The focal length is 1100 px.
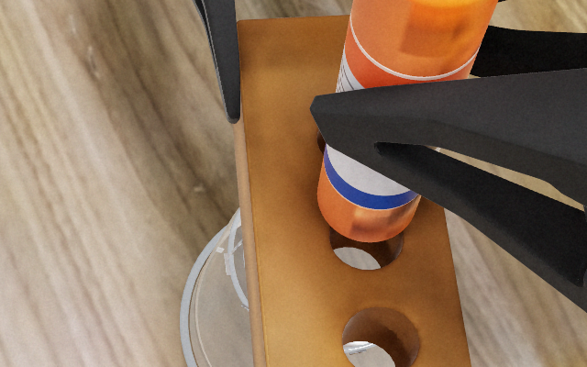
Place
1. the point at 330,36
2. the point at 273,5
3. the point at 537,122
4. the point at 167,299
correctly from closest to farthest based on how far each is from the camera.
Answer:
the point at 537,122 < the point at 330,36 < the point at 167,299 < the point at 273,5

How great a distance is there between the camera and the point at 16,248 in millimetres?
371

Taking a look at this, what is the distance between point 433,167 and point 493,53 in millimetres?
32

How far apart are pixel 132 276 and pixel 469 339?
0.375ft

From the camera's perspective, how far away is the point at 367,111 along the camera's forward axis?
0.214m

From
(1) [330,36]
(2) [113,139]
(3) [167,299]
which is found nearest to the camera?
(1) [330,36]

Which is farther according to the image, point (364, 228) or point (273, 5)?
point (273, 5)

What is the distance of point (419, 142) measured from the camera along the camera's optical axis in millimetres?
212

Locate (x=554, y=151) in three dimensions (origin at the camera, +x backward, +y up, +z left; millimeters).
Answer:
(-176, 5, -42)

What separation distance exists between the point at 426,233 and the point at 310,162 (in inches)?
1.40

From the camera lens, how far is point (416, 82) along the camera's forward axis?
21.0 cm

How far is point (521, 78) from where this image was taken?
0.190m

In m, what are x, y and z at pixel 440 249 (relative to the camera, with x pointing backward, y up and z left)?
(-0.282, -0.017, -0.038)

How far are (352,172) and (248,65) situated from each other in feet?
0.216

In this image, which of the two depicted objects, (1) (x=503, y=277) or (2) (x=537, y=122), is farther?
(1) (x=503, y=277)

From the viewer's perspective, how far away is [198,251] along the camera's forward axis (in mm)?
375

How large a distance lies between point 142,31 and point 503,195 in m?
0.221

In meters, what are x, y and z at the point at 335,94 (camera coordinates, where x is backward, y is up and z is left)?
(-0.223, 0.018, -0.008)

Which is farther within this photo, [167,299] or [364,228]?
[167,299]

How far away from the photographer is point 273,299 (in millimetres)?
274

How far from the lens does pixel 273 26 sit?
0.309 meters

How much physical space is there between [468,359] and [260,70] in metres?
0.096

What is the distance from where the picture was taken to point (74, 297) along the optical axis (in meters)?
0.365
